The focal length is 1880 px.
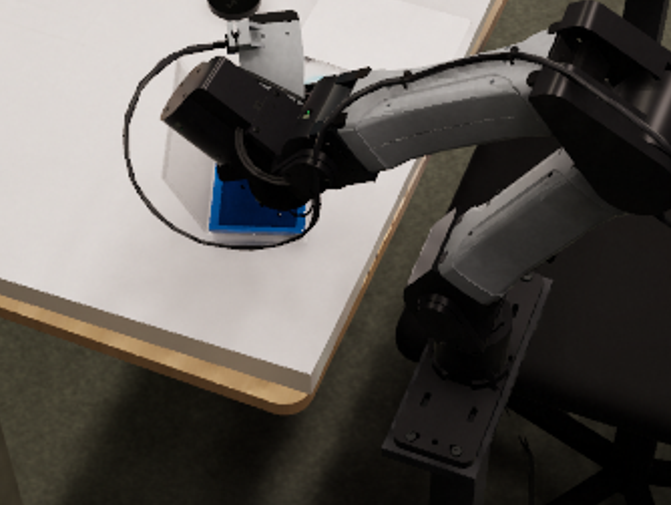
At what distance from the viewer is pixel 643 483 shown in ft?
7.27

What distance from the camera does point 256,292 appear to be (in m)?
1.62

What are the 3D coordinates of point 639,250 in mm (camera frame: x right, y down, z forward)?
(305, -2, 1879)

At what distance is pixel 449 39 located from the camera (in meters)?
1.80

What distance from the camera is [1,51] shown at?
1.80 meters

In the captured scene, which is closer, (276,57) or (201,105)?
(201,105)

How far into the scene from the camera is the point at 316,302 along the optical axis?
63.66 inches

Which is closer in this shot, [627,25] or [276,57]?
[627,25]

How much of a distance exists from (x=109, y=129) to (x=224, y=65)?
13.87 inches

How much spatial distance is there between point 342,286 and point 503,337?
178 millimetres

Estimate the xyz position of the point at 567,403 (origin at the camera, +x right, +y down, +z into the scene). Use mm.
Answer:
(223, 145, 1806)

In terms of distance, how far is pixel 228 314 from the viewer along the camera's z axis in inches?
63.30

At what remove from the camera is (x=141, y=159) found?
171.7 centimetres

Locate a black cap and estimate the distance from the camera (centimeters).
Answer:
(238, 1), 183.3 centimeters

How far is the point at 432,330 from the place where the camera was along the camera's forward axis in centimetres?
147.7

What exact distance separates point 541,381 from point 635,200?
560mm

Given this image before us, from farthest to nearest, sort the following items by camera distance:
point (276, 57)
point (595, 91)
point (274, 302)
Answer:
point (274, 302) > point (276, 57) > point (595, 91)

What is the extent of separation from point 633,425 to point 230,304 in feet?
1.42
